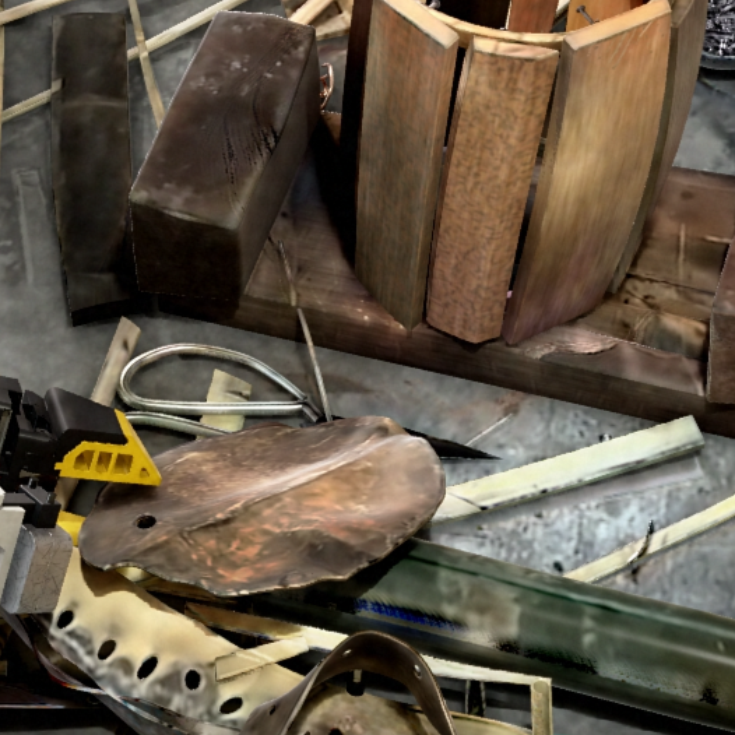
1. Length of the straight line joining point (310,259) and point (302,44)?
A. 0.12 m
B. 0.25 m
A. 0.12 m
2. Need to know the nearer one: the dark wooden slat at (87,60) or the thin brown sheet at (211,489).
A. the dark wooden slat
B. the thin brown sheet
B. the thin brown sheet
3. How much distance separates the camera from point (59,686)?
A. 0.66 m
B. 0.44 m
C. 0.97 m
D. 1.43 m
D. 1.43 m
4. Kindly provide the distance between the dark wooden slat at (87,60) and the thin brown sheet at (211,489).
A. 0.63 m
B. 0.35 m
B. 0.35 m
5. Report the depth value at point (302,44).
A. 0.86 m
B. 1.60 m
B. 1.60 m
